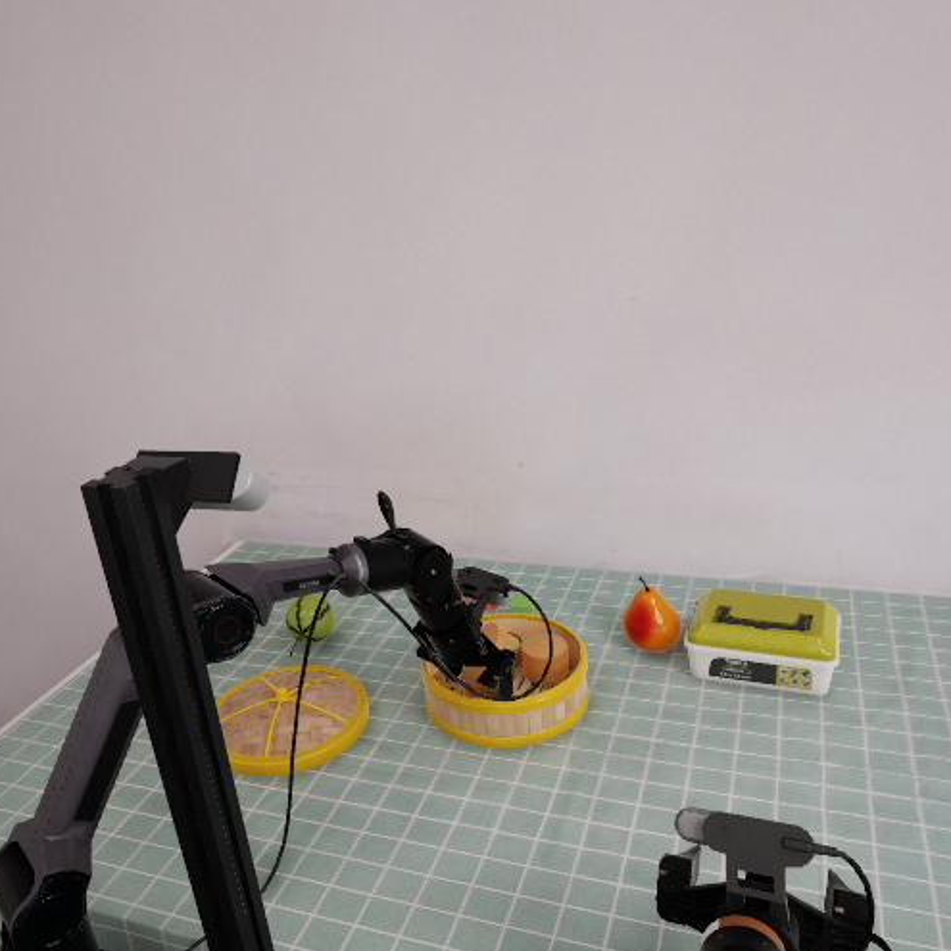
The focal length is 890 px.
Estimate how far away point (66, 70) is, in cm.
148.4
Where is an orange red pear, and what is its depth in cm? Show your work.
Position in the image: (646, 609)
Opposite edges: (630, 603), (672, 645)
Size in pixels = √((672 - 630)² + (645 - 603)²) = 59 px
Actual size ≈ 8.1 cm
Depth = focal length × actual size / size in pixels = 890 × 8.1 / 59 = 122.2 cm
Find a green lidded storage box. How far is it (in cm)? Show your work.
Position in the image: (729, 650)
Opposite edges: (756, 687), (769, 593)
Size in pixels = √((769 - 756)² + (687 - 593)²) = 95 px
Actual size ≈ 13.2 cm
Depth = focal length × actual size / size in pixels = 890 × 13.2 / 95 = 123.7 cm
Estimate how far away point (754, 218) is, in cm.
120.6
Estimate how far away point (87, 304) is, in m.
1.668
